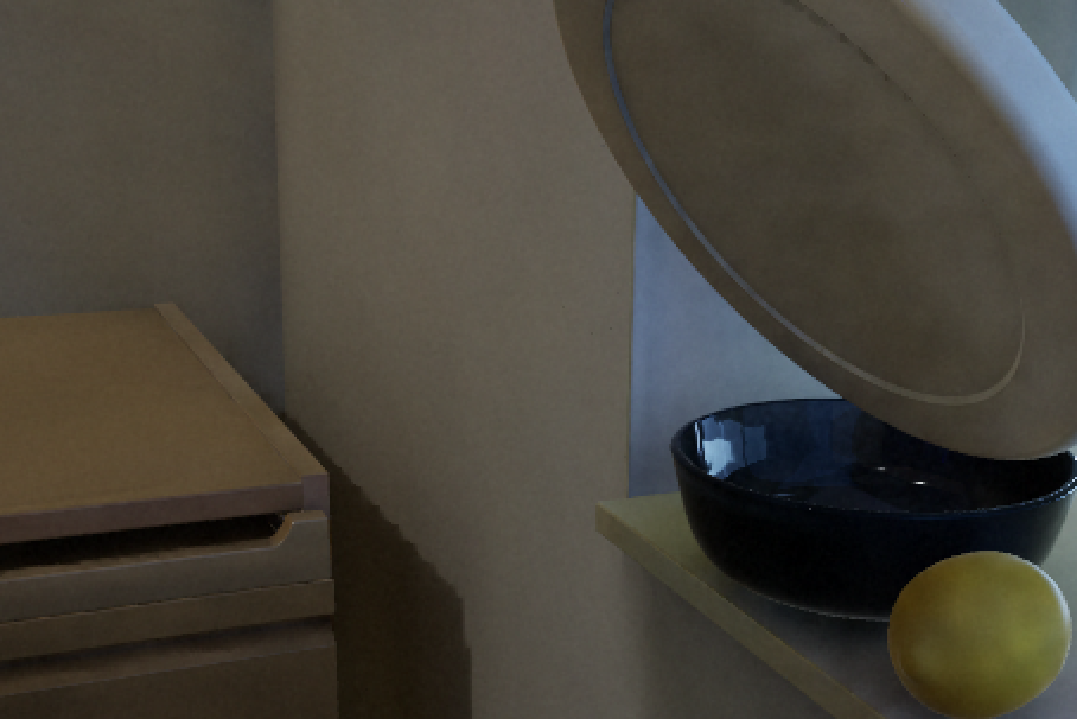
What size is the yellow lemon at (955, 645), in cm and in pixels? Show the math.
Physical size ~ 7.1 cm
Edge pixels: (896, 675), (1061, 593)
Size in the image = sqrt((1061 - 896)**2 + (675 - 593)**2) = 184 px
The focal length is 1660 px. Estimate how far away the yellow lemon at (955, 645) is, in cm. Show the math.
Depth = focal length * physical size / size in the image = 1660 * 7.1 / 184 = 64.1 cm
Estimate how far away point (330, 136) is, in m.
1.385
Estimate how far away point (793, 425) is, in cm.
84.7
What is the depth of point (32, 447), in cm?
110.2
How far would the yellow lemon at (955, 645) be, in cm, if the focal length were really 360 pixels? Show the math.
Depth = focal length * physical size / size in the image = 360 * 7.1 / 184 = 13.9 cm
